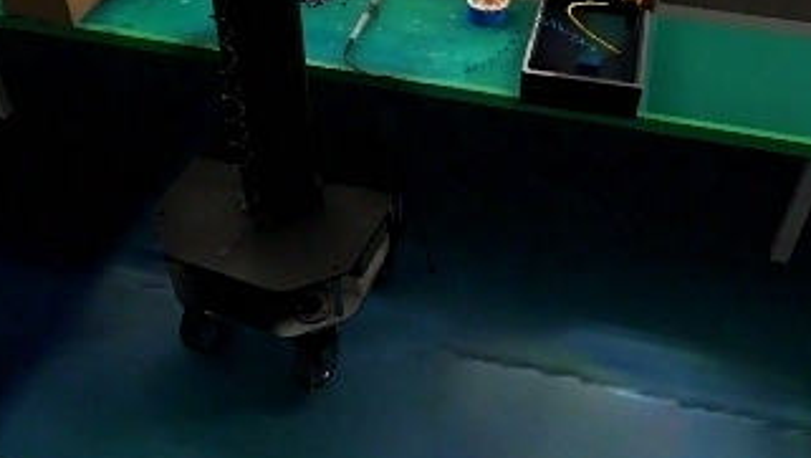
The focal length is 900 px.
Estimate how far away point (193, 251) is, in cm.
182.7
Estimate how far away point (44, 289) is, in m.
2.29
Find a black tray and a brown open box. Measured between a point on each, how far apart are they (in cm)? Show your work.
Black tray: at (589, 11), depth ≈ 196.8 cm
Brown open box: at (59, 6), depth ≈ 192.8 cm
Difference across the image ≈ 114.3 cm
Depth difference = 196.8 - 192.8 = 4.0 cm
Distance = √(difference across the image² + depth difference²) = √(114.3² + 4.0²) = 114.4 cm
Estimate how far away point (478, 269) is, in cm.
231.9
